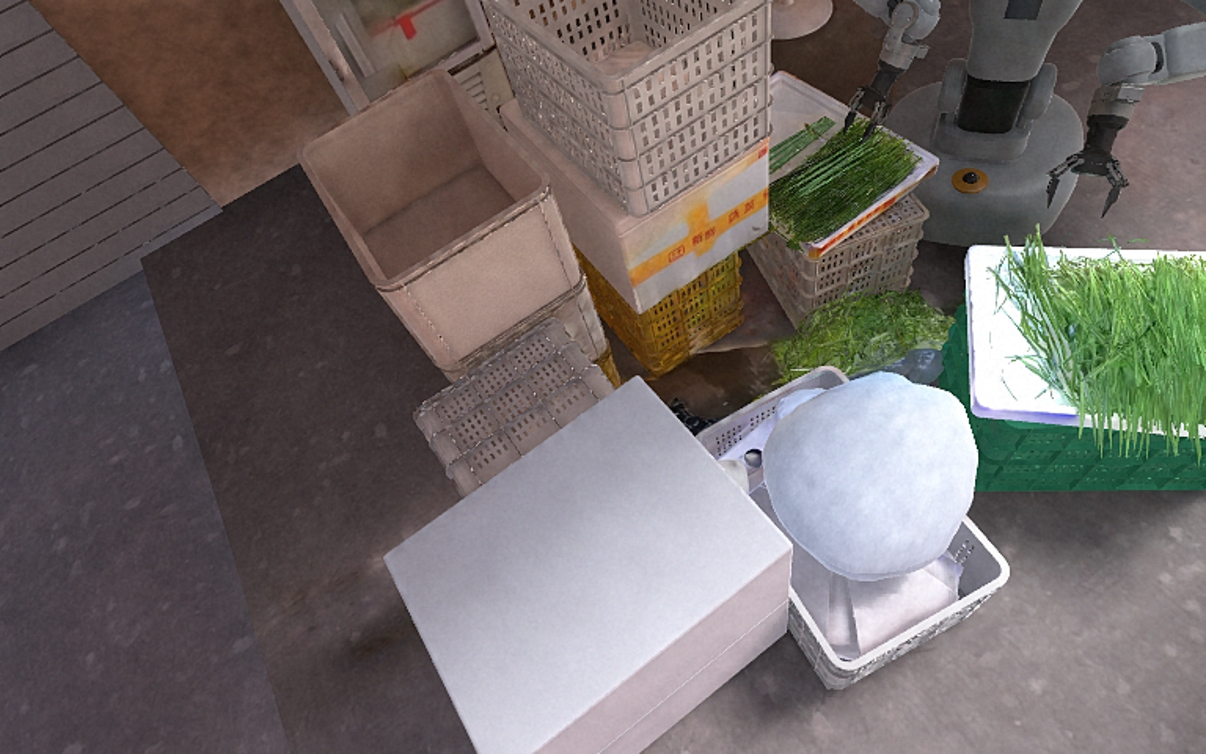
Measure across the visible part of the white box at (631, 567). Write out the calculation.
Real span ≈ 58.5 cm
Endpoints: (450, 697), (742, 489)
Apparent span = √((742 − 450)² + (697 − 489)²) = 359 px
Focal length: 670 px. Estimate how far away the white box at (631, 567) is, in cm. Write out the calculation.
Depth = focal length × real span ÷ apparent span = 670 × 58.5 ÷ 359 = 109.2 cm
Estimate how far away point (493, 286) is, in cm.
144.0
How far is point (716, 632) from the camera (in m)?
1.189
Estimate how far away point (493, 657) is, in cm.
110.0
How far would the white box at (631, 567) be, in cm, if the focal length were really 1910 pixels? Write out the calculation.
Depth = focal length × real span ÷ apparent span = 1910 × 58.5 ÷ 359 = 311.2 cm
